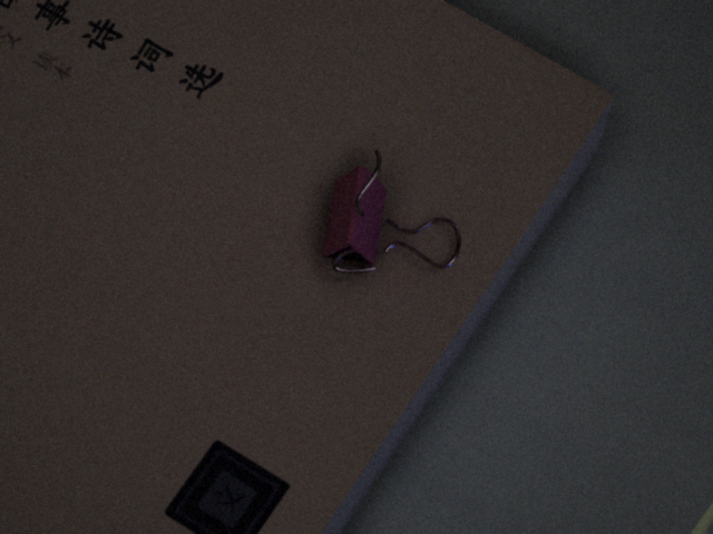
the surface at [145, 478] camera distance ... 0.35 metres.
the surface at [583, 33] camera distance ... 0.41 metres.
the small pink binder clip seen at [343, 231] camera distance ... 0.36 metres.
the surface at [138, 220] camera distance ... 0.37 metres.
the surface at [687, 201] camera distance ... 0.39 metres.
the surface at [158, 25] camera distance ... 0.38 metres.
